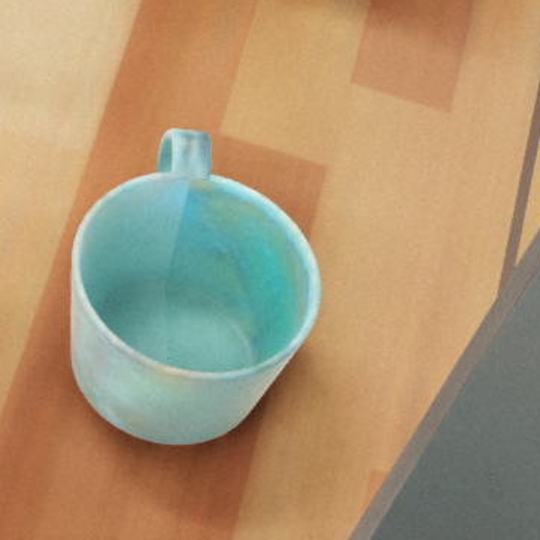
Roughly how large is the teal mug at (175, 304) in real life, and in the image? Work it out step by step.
True span ~ 6.4 cm
Edge pixels: (85, 397), (274, 204)
Apparent span = sqrt((274 - 85)**2 + (397 - 204)**2) = 270 px
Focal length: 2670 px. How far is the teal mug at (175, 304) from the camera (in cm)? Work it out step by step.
Distance = focal length * true span / apparent span = 2670 * 6.4 / 270 = 63.3 cm
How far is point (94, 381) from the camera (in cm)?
62.3
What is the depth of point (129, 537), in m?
0.62
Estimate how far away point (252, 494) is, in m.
0.63
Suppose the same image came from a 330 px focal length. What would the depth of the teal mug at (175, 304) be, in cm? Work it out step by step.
Distance = focal length * true span / apparent span = 330 * 6.4 / 270 = 7.8 cm
